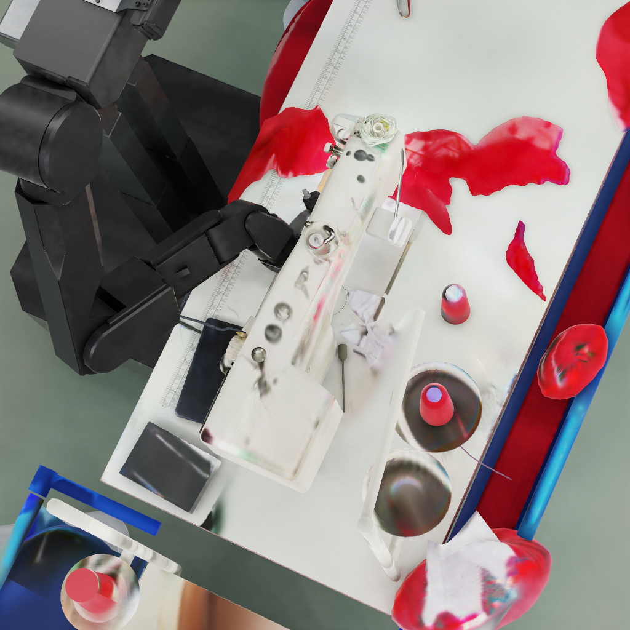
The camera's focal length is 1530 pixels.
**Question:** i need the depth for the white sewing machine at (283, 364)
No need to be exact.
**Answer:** Approx. 2.2 meters.

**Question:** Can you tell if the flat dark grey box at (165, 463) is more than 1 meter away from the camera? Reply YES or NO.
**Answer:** YES.

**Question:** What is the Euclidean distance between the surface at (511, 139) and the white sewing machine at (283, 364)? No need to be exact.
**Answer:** Approx. 0.6 meters.

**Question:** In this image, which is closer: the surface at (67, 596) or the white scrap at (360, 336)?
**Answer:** The surface at (67, 596).

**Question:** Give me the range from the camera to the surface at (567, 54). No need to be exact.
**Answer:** Approx. 2.5 meters.

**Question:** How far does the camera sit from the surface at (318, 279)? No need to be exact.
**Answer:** Approx. 2.3 meters.

